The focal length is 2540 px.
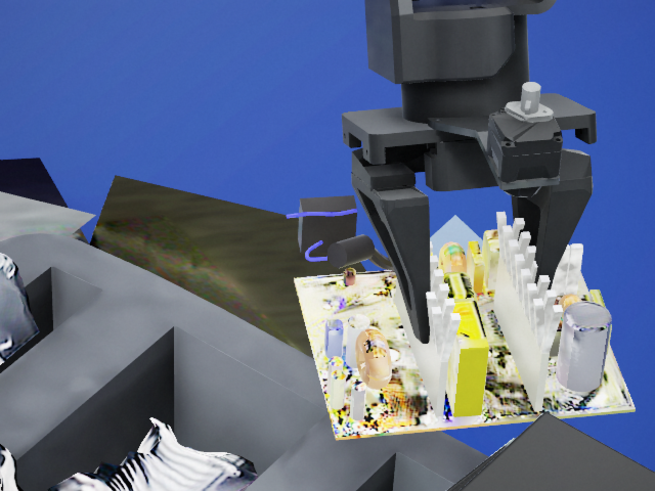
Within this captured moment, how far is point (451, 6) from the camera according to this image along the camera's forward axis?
1098mm

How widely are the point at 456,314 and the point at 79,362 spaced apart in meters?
0.239

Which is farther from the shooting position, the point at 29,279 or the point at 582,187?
the point at 29,279

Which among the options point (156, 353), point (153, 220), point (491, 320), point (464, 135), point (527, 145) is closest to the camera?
point (527, 145)

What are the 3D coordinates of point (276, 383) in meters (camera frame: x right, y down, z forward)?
(-0.025, 0.068, 1.258)

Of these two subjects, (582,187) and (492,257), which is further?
(492,257)

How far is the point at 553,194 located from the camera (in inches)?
43.53

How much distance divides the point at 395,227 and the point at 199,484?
199 mm

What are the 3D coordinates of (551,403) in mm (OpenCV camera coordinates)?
(101, 72, 1149)

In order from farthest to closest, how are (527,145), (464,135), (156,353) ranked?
(156,353), (464,135), (527,145)

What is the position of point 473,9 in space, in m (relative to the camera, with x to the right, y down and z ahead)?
(0.062, -0.101, 1.084)

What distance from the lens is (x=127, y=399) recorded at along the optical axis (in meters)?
1.271

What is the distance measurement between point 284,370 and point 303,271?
1147mm

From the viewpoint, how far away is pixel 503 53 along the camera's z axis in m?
1.087

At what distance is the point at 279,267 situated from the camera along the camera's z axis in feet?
7.917

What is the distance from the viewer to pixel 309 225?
1198 millimetres

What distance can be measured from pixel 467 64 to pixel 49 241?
33.2 centimetres

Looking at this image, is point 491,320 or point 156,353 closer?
point 491,320

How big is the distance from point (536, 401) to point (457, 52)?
16.7 centimetres

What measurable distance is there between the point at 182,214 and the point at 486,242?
1287mm

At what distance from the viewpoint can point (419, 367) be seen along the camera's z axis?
1.161 meters

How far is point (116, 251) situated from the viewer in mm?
2422

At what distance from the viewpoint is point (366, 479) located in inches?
47.77
